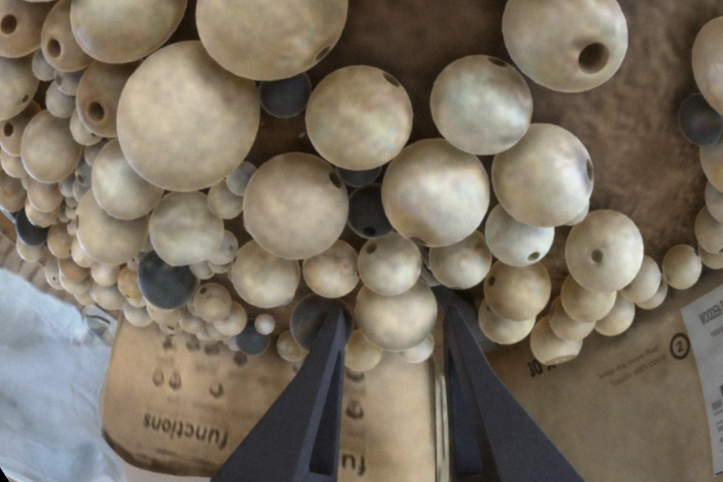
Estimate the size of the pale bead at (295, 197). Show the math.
True span ≈ 2.4 cm
Edge pixels: (295, 152), (295, 259)
Span in the image = 259 − 152 = 107 px
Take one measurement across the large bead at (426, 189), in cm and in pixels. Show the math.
True span ≈ 2.3 cm
Edge pixels: (387, 168), (482, 219)
Span in the image = √((482 − 387)² + (219 − 168)²) = 108 px
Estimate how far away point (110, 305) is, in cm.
13.1
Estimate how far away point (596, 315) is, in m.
0.101
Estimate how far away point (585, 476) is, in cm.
10.6
